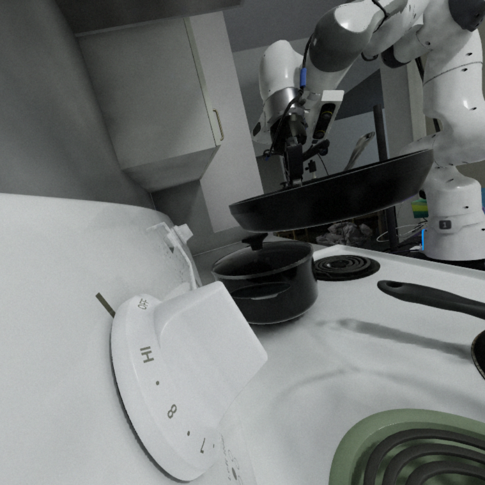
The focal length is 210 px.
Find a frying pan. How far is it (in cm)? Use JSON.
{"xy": [368, 195], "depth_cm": 21.1}
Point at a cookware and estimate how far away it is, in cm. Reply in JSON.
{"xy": [245, 267], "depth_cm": 40.9}
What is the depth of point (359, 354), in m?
0.31
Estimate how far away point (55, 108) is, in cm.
30.7
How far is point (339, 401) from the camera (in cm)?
25.2
